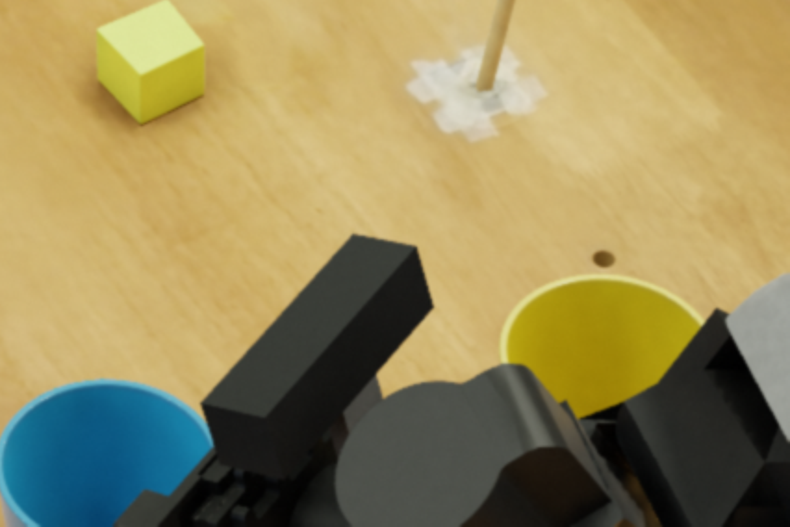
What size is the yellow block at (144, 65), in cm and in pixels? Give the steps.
True size ≈ 4.4 cm
Endpoints: (103, 85), (199, 39)
Size in pixels = sqrt((199 - 103)^2 + (85 - 39)^2) = 106 px
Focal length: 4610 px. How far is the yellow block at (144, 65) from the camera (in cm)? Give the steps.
Distance from the camera = focal length * true size / size in pixels = 4610 * 4.4 / 106 = 191.4 cm
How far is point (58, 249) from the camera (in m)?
1.75
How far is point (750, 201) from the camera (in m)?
1.78
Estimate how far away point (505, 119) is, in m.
1.80
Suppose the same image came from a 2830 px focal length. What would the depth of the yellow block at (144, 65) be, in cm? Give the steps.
Distance from the camera = focal length * true size / size in pixels = 2830 * 4.4 / 106 = 117.5 cm
